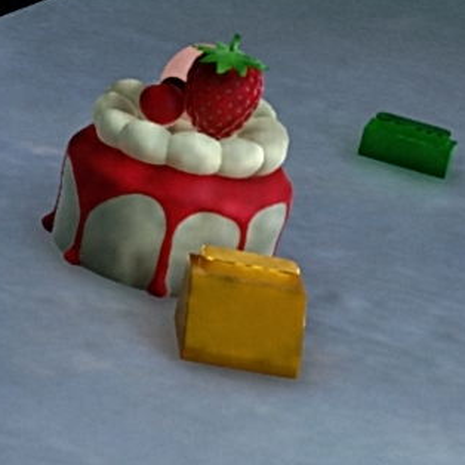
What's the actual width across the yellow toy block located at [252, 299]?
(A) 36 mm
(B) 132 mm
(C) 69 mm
A

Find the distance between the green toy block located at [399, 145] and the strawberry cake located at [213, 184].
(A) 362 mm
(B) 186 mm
B

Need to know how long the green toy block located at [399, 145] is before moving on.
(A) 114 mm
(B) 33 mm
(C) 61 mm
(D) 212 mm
B

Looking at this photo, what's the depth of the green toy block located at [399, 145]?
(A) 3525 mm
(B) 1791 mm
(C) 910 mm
C

